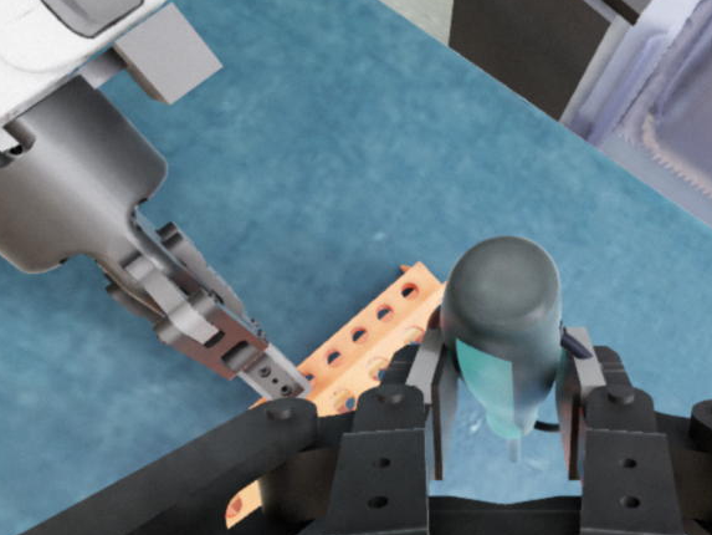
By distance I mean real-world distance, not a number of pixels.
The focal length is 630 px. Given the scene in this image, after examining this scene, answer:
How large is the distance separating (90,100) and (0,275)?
223mm

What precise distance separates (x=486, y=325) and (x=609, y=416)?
2.8cm

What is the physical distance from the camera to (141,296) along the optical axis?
0.962 ft

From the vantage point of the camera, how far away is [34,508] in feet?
1.431

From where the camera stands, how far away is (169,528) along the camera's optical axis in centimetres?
9.0

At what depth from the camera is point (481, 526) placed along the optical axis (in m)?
0.077

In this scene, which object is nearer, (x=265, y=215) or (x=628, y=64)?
(x=265, y=215)

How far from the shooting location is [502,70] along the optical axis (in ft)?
2.143

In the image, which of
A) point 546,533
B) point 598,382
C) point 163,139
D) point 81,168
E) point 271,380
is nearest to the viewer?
point 546,533

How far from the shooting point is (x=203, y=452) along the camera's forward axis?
10.4 cm

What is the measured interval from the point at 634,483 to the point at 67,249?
25.9cm

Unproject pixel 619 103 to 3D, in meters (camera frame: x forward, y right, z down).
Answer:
(0.812, 0.351, -0.219)

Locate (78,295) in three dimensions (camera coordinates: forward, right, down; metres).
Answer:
(0.463, -0.167, 0.023)

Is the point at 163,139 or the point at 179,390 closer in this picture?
the point at 179,390

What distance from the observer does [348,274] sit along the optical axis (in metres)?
0.453

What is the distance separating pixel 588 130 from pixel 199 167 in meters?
0.554

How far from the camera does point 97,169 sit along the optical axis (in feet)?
0.934

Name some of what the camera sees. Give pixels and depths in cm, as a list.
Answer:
- large screwdriver [486,288]: 11.7 cm
